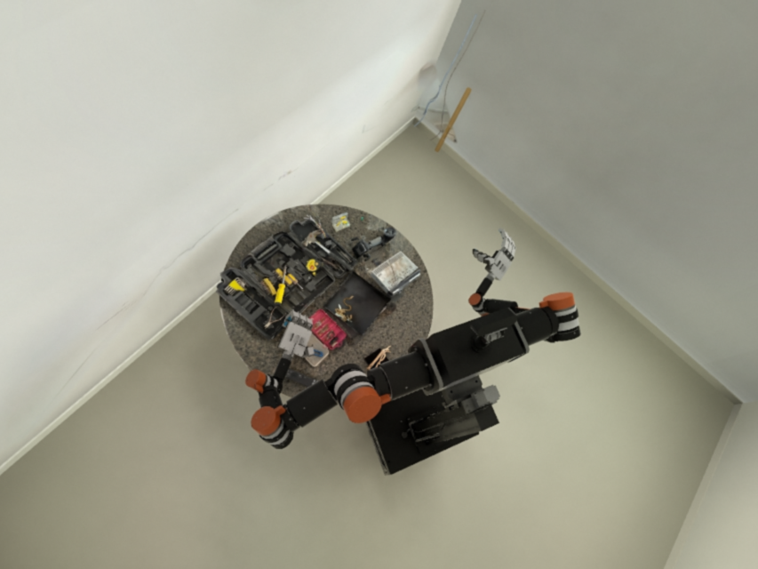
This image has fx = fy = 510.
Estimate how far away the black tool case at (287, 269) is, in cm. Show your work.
True size ≈ 46.7 cm
Opposite edges: (239, 313), (316, 243)
Apparent size = √((316 − 239)² + (313 − 243)²) = 104 px
Depth = focal length × true size / apparent size = 510 × 46.7 / 104 = 229.0 cm
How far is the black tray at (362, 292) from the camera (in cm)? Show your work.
True size ≈ 22.4 cm
Opposite edges: (337, 288), (376, 318)
Apparent size = √((376 − 337)² + (318 − 288)²) = 49 px
Depth = focal length × true size / apparent size = 510 × 22.4 / 49 = 233.1 cm
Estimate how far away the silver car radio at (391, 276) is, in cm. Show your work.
True size ≈ 19.3 cm
Opposite edges: (380, 286), (410, 260)
Apparent size = √((410 − 380)² + (286 − 260)²) = 40 px
Depth = focal length × true size / apparent size = 510 × 19.3 / 40 = 246.1 cm
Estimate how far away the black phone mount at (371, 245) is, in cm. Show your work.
True size ≈ 19.6 cm
Opposite edges: (352, 251), (390, 240)
Apparent size = √((390 − 352)² + (251 − 240)²) = 40 px
Depth = focal length × true size / apparent size = 510 × 19.6 / 40 = 249.9 cm
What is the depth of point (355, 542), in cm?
267.7
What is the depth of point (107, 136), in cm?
140.5
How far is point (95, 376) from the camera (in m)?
2.467
